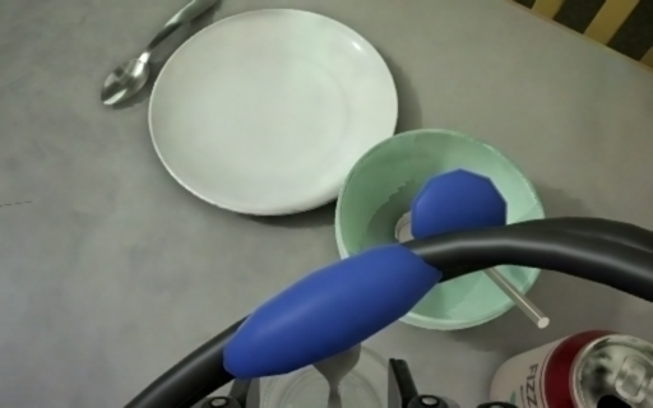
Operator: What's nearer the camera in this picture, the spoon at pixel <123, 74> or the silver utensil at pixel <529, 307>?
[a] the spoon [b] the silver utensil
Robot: [b] the silver utensil
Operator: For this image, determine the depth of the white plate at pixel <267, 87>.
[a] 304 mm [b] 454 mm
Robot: [b] 454 mm
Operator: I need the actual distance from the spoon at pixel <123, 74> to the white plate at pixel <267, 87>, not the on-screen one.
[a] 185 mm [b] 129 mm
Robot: [b] 129 mm
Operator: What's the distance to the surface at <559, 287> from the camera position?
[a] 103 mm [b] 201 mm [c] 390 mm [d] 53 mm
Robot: [c] 390 mm
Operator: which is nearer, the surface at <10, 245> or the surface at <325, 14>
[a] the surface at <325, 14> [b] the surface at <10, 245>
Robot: [b] the surface at <10, 245>
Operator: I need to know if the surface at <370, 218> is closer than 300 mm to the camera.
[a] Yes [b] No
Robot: [b] No
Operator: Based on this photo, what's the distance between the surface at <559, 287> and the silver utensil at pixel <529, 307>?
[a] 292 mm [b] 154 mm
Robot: [b] 154 mm
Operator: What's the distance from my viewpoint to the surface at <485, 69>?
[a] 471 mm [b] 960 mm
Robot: [a] 471 mm
